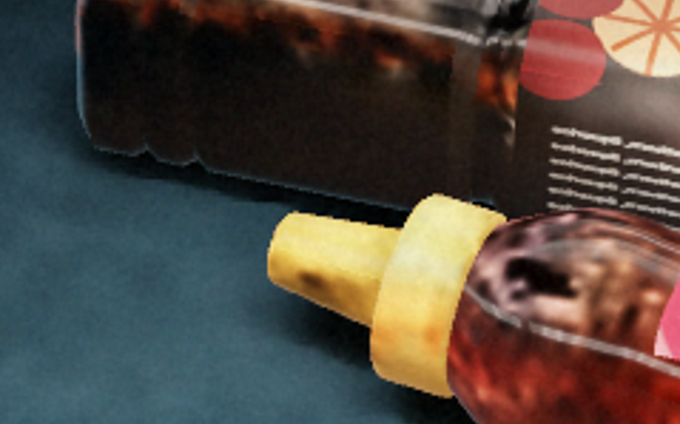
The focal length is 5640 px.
How far is the dark red syrup bottle at pixel [655, 337] from me, looking through this camera?
1. 0.18m 2. 1.12m 3. 0.61m 4. 0.34m
Answer: 2. 1.12m
What's the camera's distance to the surface at [38, 377]?
1. 2.17m 2. 1.17m
Answer: 2. 1.17m
How far is it from the dark red syrup bottle at pixel [655, 337] over to the surface at [516, 9]?
1. 0.08m 2. 0.17m
Answer: 1. 0.08m
distance camera the surface at [260, 297]
1. 1.18m 2. 0.36m 3. 0.65m
Answer: 1. 1.18m
Distance of the surface at [55, 268] from camera < 2m?
1. Yes 2. No
Answer: 1. Yes
